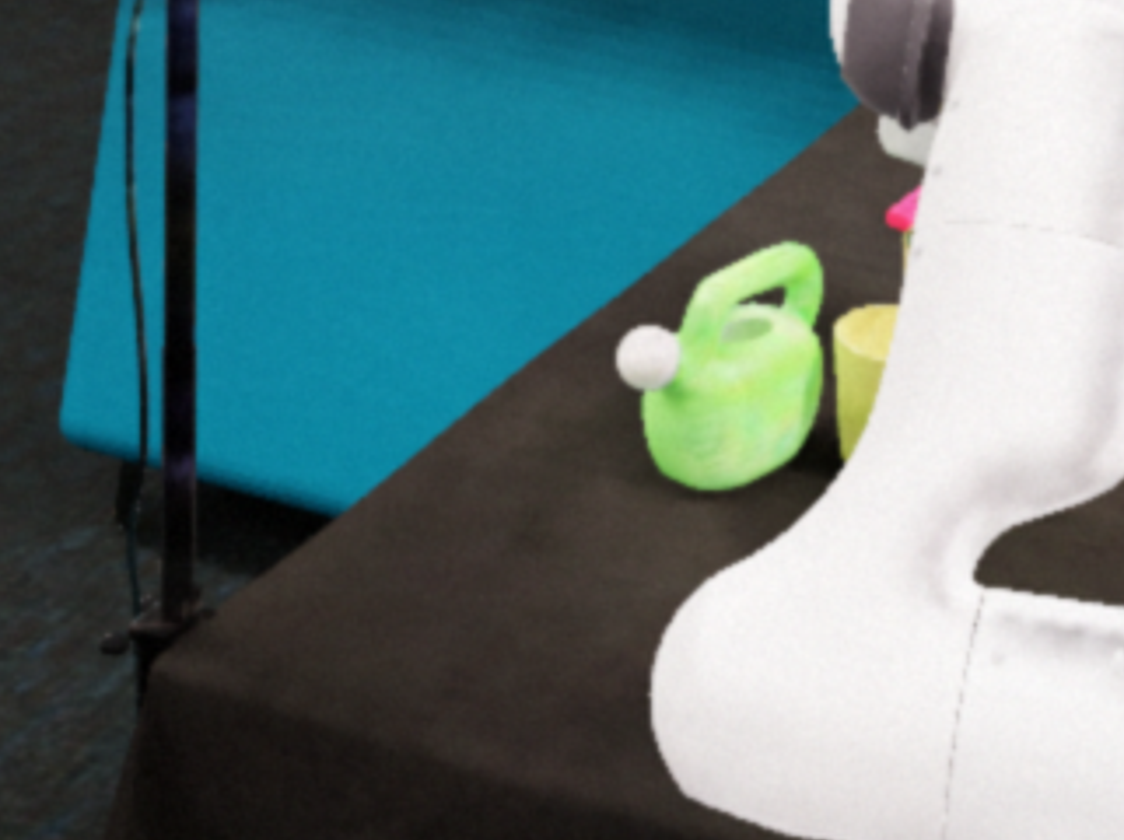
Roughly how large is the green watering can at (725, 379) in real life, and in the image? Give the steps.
True span ≈ 10.8 cm
Edge pixels: (644, 417), (815, 338)
Span in the image = √((815 - 644)² + (417 - 338)²) = 188 px
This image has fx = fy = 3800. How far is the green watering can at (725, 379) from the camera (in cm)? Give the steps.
Distance = focal length · true span / span in the image = 3800 · 10.8 / 188 = 218.3 cm
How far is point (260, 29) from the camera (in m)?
2.996
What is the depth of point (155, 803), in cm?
194.3
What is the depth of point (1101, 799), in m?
1.475
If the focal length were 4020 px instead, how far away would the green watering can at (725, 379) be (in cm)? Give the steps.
Distance = focal length · true span / span in the image = 4020 · 10.8 / 188 = 230.9 cm
